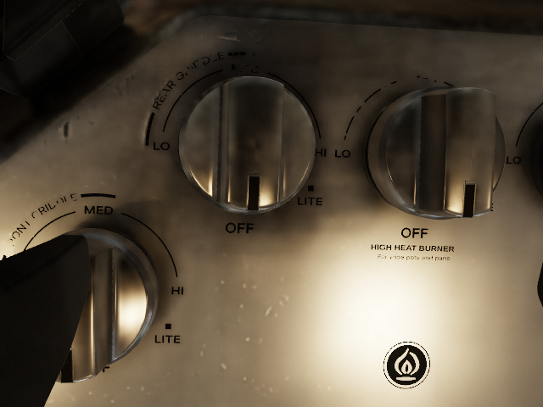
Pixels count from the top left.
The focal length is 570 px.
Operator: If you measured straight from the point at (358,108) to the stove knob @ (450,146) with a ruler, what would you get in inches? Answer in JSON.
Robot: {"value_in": 1.8}
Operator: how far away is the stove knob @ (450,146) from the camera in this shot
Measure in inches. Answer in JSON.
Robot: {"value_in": 6.4}
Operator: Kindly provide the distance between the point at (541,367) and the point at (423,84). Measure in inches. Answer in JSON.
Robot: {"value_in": 4.5}
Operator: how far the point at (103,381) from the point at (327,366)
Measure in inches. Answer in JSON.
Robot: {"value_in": 3.1}
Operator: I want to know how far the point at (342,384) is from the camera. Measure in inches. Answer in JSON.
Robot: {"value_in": 8.1}
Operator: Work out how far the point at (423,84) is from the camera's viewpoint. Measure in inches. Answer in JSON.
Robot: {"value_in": 7.9}
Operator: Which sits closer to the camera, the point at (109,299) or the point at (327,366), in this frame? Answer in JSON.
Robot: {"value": "point at (109,299)"}
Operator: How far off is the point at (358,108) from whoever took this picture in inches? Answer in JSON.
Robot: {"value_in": 7.9}
